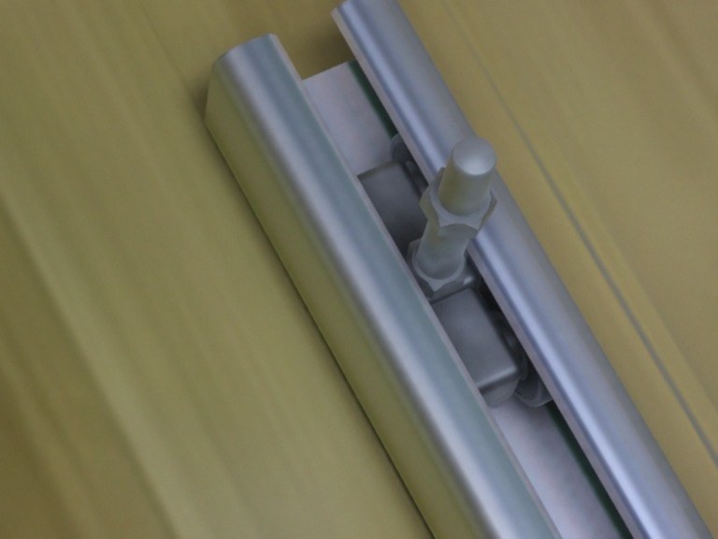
[request] What distance is pixel [486, 281] from the camera at?
[reply] 681 mm
[request] From the camera, how far is pixel [130, 141]?
[reply] 726 mm
[request] Pixel [130, 141] is how far from pixel [275, 182]?
[reply] 55 mm
[request] For this image, determine the depth of pixel [26, 308].
[reply] 704 mm
